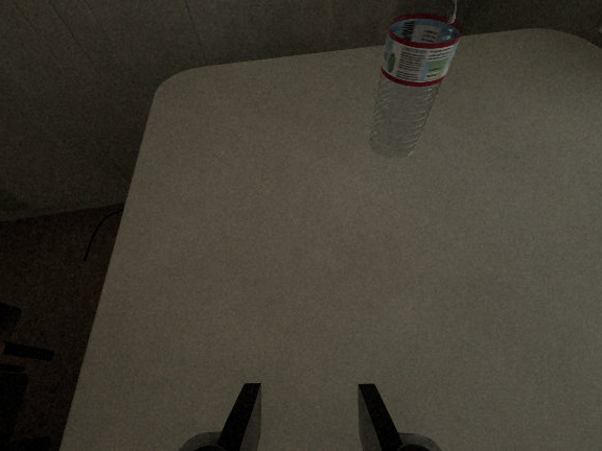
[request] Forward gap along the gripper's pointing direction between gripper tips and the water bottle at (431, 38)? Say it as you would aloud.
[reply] nine centimetres
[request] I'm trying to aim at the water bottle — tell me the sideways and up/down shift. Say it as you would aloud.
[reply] ten centimetres right; twenty-four centimetres up
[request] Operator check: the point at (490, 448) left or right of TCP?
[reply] right
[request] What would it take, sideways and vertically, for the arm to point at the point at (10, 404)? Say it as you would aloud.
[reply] thirty-two centimetres left; eleven centimetres down
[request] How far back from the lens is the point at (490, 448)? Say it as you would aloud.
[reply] eighteen centimetres
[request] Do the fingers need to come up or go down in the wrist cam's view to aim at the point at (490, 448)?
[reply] down
